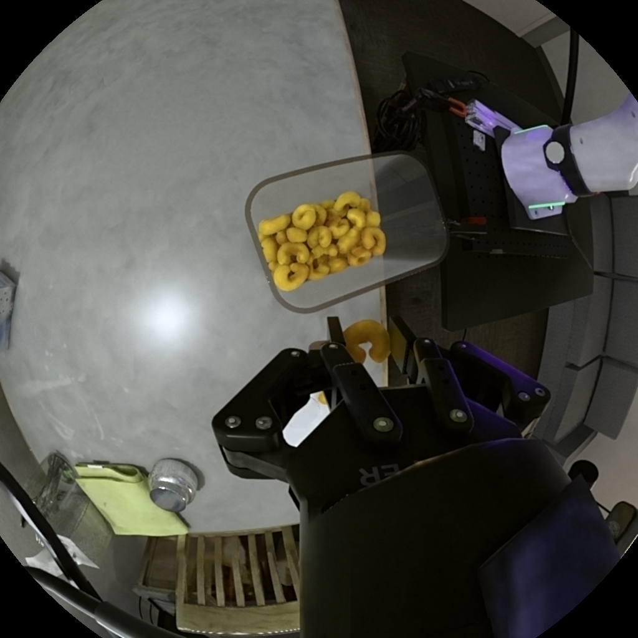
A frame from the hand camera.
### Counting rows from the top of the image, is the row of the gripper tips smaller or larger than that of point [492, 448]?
smaller

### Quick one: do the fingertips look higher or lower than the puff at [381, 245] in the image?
lower

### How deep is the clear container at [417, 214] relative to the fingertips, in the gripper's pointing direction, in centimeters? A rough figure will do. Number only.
9

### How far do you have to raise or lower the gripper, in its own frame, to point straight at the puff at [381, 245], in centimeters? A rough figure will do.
up 4

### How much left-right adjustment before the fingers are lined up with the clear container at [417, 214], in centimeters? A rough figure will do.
right 7

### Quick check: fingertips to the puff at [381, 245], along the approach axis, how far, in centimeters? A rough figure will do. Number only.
15

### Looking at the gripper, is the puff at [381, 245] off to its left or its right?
right

